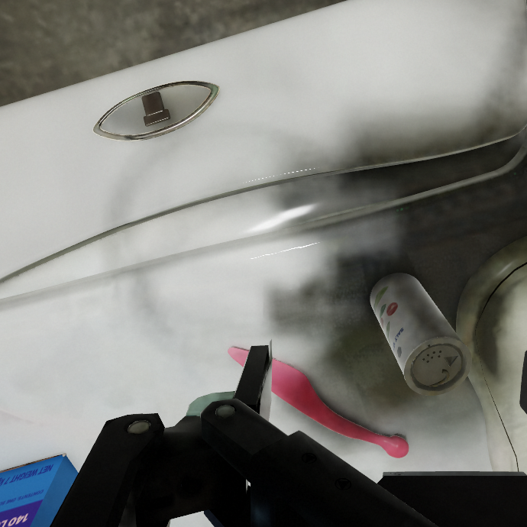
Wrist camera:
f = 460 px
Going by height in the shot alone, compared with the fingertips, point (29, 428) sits lower.
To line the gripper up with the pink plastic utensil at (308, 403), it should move 31 mm to the left and 127 mm down.
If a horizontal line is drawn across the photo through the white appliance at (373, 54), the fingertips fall below it.
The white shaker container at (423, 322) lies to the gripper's right.
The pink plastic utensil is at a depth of 373 mm.
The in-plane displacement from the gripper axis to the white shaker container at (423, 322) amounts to 40 mm to the right and 29 mm down.
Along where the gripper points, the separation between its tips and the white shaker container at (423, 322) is 109 mm.
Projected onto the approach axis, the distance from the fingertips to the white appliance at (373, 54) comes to 194 mm.
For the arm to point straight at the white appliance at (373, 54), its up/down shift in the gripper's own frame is 143 mm up.
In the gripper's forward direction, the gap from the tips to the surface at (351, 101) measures 185 mm.
